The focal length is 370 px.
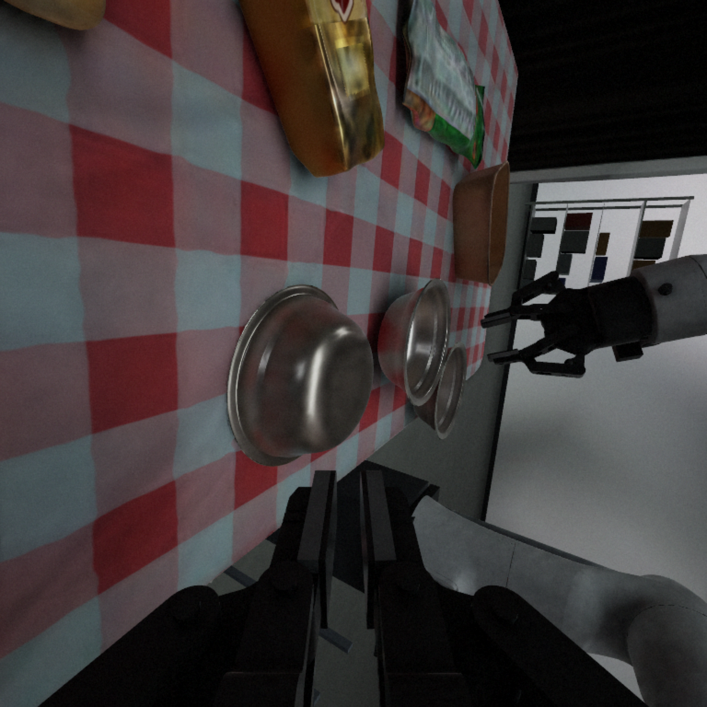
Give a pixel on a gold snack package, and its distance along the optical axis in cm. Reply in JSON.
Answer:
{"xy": [337, 128], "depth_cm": 20.0}

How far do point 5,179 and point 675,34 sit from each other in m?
0.941

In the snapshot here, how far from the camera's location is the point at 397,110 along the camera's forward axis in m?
0.338

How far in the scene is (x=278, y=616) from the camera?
0.072 meters

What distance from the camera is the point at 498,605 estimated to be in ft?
0.238

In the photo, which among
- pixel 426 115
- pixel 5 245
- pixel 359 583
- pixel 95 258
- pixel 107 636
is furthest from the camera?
pixel 359 583

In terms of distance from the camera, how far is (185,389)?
194 mm

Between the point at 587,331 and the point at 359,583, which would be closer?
the point at 587,331

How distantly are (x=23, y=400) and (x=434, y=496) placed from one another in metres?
0.605

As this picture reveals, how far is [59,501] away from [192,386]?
7.2 cm

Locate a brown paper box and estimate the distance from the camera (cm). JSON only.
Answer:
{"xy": [473, 194], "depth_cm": 49.0}

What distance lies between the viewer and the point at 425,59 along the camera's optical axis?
32.6 centimetres

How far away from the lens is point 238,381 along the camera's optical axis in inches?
8.71

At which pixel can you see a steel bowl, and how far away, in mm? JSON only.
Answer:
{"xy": [272, 388], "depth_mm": 218}

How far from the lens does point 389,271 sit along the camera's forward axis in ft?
1.242

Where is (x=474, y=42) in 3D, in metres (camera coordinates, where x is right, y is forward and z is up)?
(0.159, 0.485, 0.407)

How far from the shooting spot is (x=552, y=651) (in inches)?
2.60

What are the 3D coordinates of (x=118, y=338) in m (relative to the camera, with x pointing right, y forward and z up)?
(-0.102, 0.161, 0.007)

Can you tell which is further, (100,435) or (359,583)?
(359,583)

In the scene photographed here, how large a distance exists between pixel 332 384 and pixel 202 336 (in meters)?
0.081
